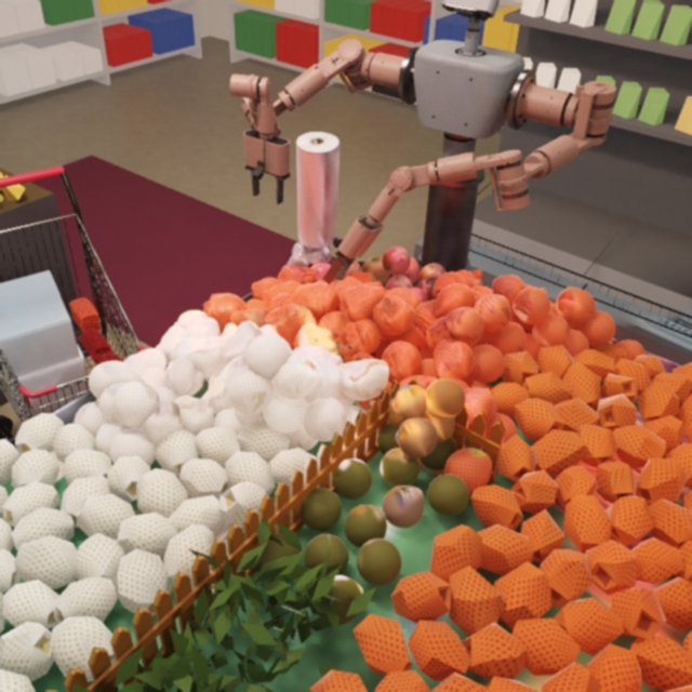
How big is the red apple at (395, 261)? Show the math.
True span ≈ 8.1 cm
Endpoints: (386, 271), (406, 250)
Apparent span = √((406 - 386)² + (271 - 250)²) = 29 px
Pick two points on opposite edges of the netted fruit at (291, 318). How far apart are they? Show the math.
True span ≈ 8.7 cm
Endpoints: (276, 331), (306, 308)
Apparent span = √((306 - 276)² + (331 - 308)²) = 38 px
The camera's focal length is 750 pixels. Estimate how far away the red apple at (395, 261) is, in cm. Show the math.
Distance = focal length × true span / apparent span = 750 × 8.1 / 29 = 209.5 cm
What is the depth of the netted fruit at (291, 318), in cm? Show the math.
Distance = focal length × true span / apparent span = 750 × 8.7 / 38 = 171.7 cm
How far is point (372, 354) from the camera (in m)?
1.78
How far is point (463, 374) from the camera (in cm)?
162.1
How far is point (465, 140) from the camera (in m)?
2.26
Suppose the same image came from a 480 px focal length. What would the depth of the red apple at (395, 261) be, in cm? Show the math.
Distance = focal length × true span / apparent span = 480 × 8.1 / 29 = 134.1 cm
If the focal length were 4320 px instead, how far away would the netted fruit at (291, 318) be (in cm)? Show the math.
Distance = focal length × true span / apparent span = 4320 × 8.7 / 38 = 989.1 cm
